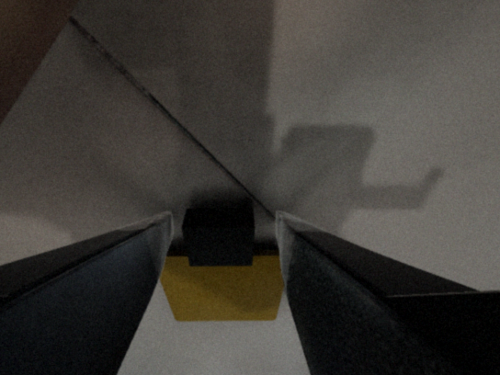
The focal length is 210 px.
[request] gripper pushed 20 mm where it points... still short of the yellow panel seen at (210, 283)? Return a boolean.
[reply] false
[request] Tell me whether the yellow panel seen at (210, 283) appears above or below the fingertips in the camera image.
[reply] below
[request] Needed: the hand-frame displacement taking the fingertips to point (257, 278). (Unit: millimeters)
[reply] right by 16 mm, down by 29 mm, forward by 7 mm
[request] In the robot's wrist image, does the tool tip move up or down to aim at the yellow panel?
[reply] down
